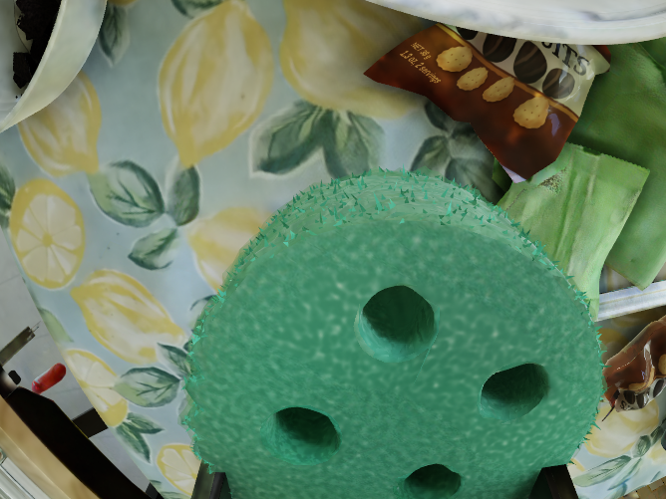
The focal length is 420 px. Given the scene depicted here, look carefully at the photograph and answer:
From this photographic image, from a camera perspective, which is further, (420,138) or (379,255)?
(420,138)

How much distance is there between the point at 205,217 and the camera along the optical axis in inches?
8.87

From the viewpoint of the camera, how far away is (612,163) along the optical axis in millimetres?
173

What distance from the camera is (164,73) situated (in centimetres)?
20.0

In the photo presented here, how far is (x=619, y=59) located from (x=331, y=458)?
0.744ft

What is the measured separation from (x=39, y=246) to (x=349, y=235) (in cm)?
27.0

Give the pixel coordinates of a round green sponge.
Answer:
(329, 403)

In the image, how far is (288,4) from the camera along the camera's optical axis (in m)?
0.18

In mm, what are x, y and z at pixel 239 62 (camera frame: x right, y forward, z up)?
(-49, 197, 97)

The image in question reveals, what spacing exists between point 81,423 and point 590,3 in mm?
1590

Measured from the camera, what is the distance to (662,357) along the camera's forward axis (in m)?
0.20

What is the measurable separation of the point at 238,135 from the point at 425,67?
0.10 metres

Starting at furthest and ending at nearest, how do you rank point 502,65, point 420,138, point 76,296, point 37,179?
point 76,296 > point 37,179 > point 420,138 > point 502,65

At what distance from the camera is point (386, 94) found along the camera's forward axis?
19.8cm

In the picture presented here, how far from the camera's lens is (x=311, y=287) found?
0.237 ft

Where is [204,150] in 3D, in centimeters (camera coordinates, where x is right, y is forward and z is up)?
(-7.0, 21.3, 5.3)

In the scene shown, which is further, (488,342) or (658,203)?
(658,203)

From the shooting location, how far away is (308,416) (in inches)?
3.96
